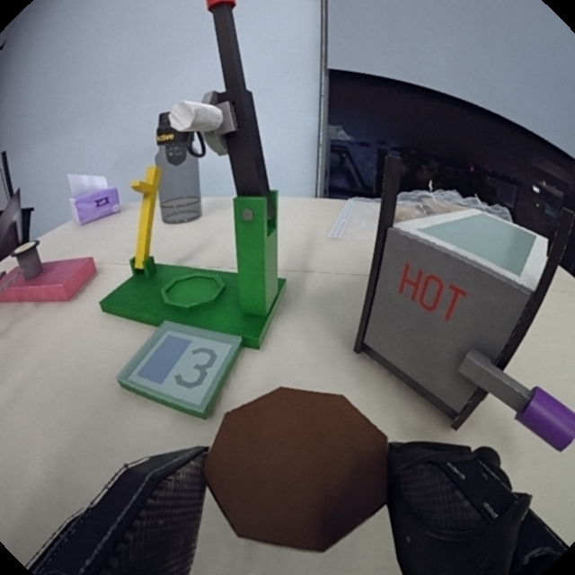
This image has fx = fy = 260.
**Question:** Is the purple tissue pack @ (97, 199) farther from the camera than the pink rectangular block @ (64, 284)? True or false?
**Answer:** true

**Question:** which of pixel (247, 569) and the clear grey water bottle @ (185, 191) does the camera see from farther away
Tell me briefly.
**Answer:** The clear grey water bottle @ (185, 191), I'd say.

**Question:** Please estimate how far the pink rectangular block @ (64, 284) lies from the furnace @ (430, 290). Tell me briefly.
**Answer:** My estimate is 12.4 in.

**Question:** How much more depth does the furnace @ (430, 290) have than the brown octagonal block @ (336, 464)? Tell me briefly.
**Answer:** 2.4 in behind.

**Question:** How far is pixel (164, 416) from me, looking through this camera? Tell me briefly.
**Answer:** Maybe 5.0 in.

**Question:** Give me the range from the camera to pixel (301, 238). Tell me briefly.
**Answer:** Looks like 14.5 in.

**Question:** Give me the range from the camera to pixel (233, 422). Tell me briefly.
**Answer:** The camera is 2.4 in from pixel (233, 422).

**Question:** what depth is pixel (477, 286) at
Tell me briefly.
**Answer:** Roughly 3.6 in from the viewpoint.

